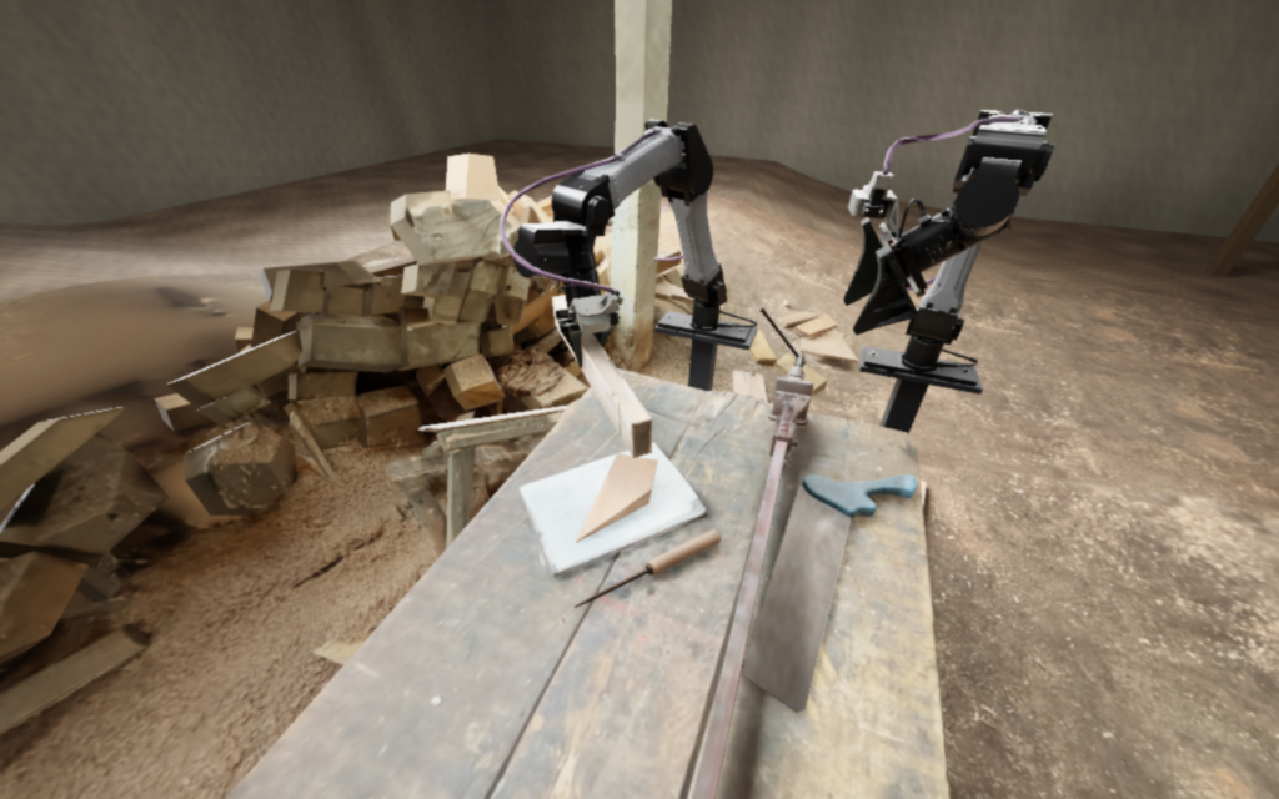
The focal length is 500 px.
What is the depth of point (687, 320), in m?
1.18
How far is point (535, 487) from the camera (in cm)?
74.8
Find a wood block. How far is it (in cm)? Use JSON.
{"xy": [465, 182], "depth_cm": 103.7}
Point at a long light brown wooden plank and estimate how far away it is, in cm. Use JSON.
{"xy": [632, 415], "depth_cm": 66.5}
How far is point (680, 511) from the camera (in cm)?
71.3
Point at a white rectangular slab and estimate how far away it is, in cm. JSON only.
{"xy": [560, 524], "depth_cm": 68.8}
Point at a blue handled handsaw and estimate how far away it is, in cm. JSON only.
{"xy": [799, 562], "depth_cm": 64.8}
